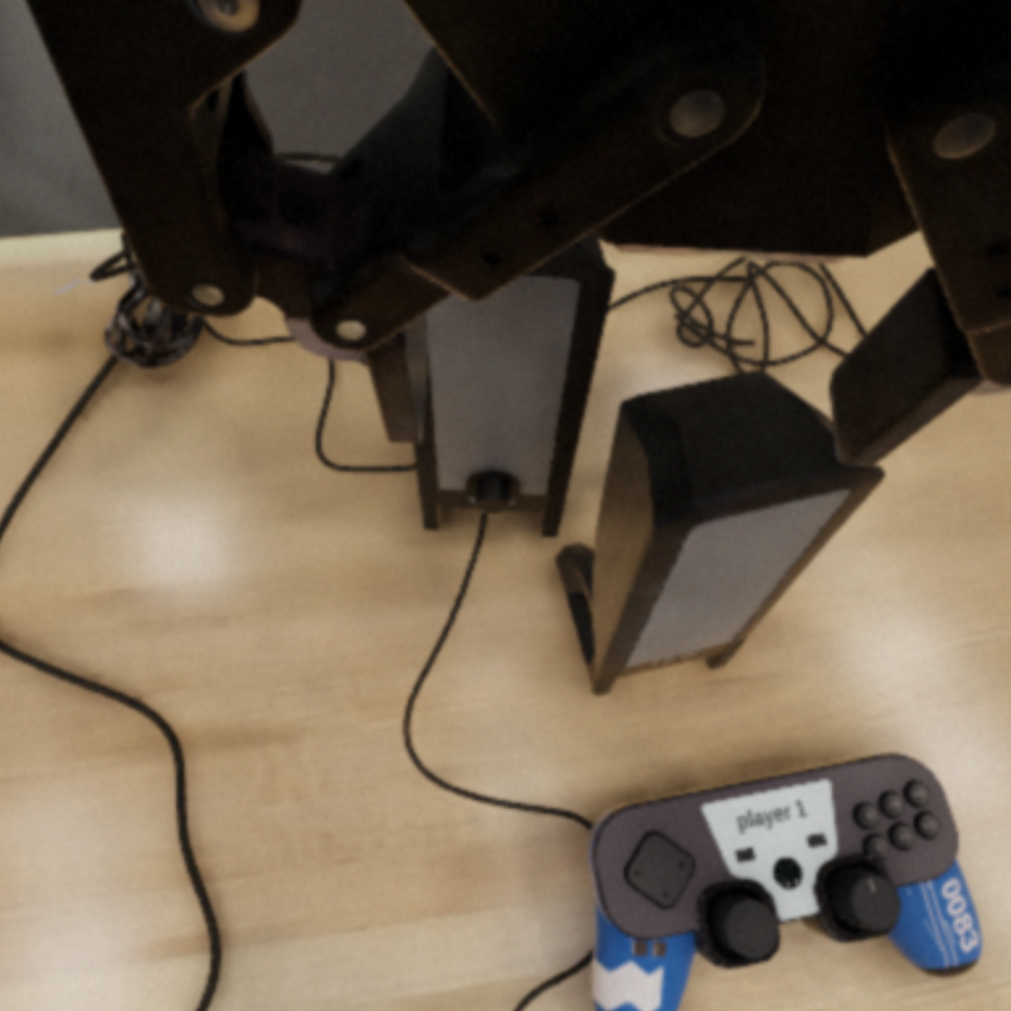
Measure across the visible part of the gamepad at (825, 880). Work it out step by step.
Real size ≈ 14.0 cm
Edges: (595, 934), (958, 850)
Size in the image = √((958 − 595)² + (934 − 850)²) = 373 px
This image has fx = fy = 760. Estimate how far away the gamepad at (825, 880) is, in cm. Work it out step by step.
Depth = focal length × real size ÷ size in the image = 760 × 14.0 ÷ 373 = 28.5 cm
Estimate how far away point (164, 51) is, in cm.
6.7
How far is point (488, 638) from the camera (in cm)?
34.5
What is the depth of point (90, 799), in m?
0.32
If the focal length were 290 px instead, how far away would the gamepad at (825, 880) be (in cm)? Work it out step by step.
Depth = focal length × real size ÷ size in the image = 290 × 14.0 ÷ 373 = 10.9 cm
